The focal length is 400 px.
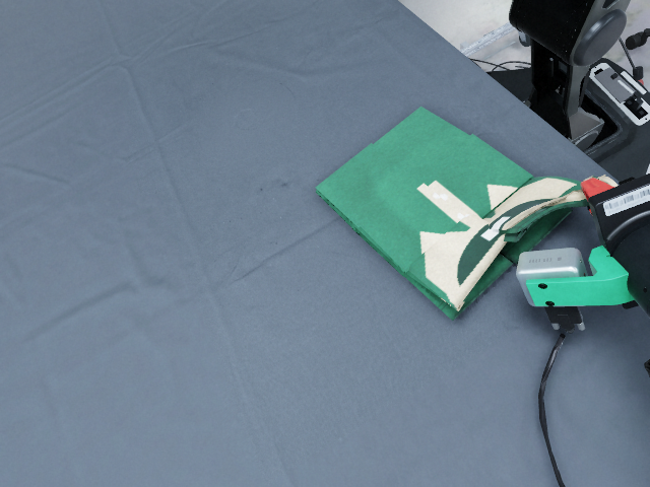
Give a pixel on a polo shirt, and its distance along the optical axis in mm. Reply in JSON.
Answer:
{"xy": [455, 251], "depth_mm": 391}

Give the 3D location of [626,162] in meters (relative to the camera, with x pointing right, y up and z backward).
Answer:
(0.782, 0.210, -1.031)

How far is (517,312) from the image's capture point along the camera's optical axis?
1.251ft

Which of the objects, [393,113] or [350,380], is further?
[393,113]

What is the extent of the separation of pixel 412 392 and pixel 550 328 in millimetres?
141

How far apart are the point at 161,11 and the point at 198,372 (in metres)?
0.709

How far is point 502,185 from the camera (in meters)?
0.421

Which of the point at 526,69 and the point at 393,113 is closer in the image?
the point at 393,113

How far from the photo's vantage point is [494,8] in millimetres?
1881

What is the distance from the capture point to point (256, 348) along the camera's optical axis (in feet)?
1.393

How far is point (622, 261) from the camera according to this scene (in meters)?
0.268

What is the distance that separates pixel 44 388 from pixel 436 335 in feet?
1.470

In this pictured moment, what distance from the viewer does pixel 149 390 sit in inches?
16.96

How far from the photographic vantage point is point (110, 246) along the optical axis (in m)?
0.535

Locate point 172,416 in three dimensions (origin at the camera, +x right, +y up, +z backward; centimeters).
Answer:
(-15.9, -18.0, -41.2)

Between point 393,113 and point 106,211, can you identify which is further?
point 106,211

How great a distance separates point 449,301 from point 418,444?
0.129m

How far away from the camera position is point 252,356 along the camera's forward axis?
0.422m
